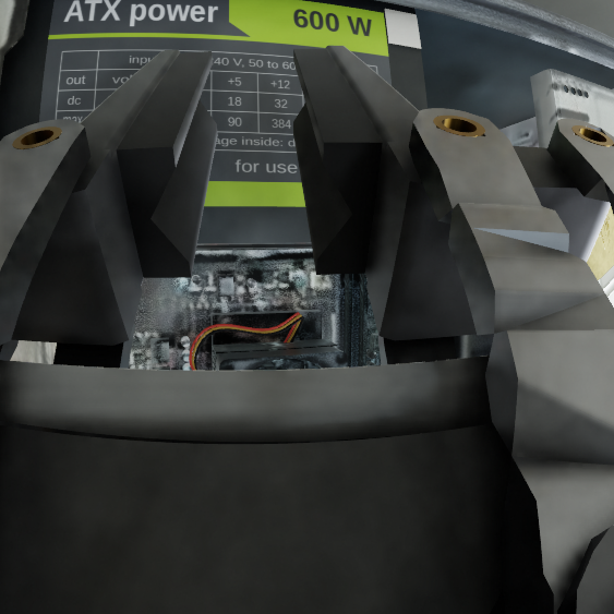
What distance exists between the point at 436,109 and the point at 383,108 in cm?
1.4

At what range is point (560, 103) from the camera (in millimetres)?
159

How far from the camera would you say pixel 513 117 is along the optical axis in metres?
0.293

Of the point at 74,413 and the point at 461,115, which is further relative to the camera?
the point at 461,115

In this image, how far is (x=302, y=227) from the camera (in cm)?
13.2

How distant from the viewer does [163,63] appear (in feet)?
0.258

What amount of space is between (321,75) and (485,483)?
0.242 ft

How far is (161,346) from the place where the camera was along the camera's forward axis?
0.259 m

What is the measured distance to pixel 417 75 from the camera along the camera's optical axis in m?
0.139

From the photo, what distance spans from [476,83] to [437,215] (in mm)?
240

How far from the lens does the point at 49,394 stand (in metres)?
0.025

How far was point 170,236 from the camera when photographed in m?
0.062

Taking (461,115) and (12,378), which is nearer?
(12,378)

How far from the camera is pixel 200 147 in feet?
0.283

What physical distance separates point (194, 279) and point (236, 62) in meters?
0.154

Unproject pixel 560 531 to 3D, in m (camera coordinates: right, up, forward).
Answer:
(0.011, -0.010, 0.016)

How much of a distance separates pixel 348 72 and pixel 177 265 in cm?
4.6

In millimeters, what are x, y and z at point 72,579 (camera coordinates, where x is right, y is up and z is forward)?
(-11, -14, 17)

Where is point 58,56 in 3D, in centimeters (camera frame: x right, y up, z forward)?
(-7.2, 7.1, 10.3)

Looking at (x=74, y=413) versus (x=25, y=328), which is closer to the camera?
(x=74, y=413)
